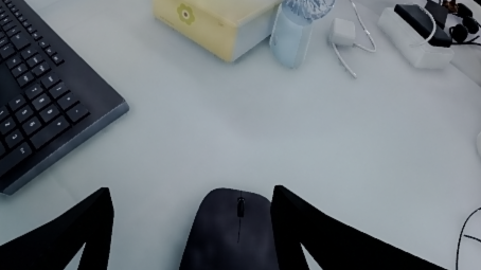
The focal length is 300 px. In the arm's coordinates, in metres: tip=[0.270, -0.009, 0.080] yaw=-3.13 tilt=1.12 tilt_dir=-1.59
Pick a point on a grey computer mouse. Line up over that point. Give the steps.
Grey computer mouse: at (226, 265)
Spot straight below the gripper: (185, 247)
Error right in the picture ≈ 0.024 m
Error up in the picture ≈ -0.014 m
Picture right, in the arm's axes = (cos(yaw), sin(yaw)) = (cos(-3.13), sin(-3.13)) = (-1.000, -0.012)
Picture up, in the arm's axes = (-sin(yaw), cos(yaw)) = (0.012, -1.000)
Move = error right × picture right + error up × picture up = 0.024 × (-1.000, -0.012) + (-0.014) × (0.012, -1.000) = (-0.024, 0.014) m
Target = tip + move = (0.270, -0.009) + (-0.024, 0.014) = (0.246, 0.005) m
Distance to move = √((-0.024)² + 0.014²) = 0.028 m
Already lined up (within 0.02 m)? 0.028 ≥ 0.02, so no
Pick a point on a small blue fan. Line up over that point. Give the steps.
Small blue fan: at (284, 45)
Spot straight below the gripper: (185, 247)
Error right in the picture ≈ 0.105 m
Error up in the picture ≈ 0.202 m
Picture right, in the arm's axes = (cos(yaw), sin(yaw)) = (cos(-3.13), sin(-3.13)) = (-1.000, -0.012)
Picture up, in the arm's axes = (-sin(yaw), cos(yaw)) = (0.012, -1.000)
Move = error right × picture right + error up × picture up = 0.105 × (-1.000, -0.012) + 0.202 × (0.012, -1.000) = (-0.103, -0.203) m
Target = tip + move = (0.270, -0.009) + (-0.103, -0.203) = (0.167, -0.212) m
Distance to move = √((-0.103)² + (-0.203)²) = 0.228 m
Already lined up (within 0.02 m)? 0.228 ≥ 0.02, so no
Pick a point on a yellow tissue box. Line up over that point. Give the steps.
Yellow tissue box: at (214, 12)
Spot straight below the gripper: (185, 247)
Error right in the picture ≈ 0.028 m
Error up in the picture ≈ 0.217 m
Picture right, in the arm's axes = (cos(yaw), sin(yaw)) = (cos(-3.13), sin(-3.13)) = (-1.000, -0.012)
Picture up, in the arm's axes = (-sin(yaw), cos(yaw)) = (0.012, -1.000)
Move = error right × picture right + error up × picture up = 0.028 × (-1.000, -0.012) + 0.217 × (0.012, -1.000) = (-0.025, -0.217) m
Target = tip + move = (0.270, -0.009) + (-0.025, -0.217) = (0.245, -0.226) m
Distance to move = √((-0.025)² + (-0.217)²) = 0.218 m
Already lined up (within 0.02 m)? 0.218 ≥ 0.02, so no
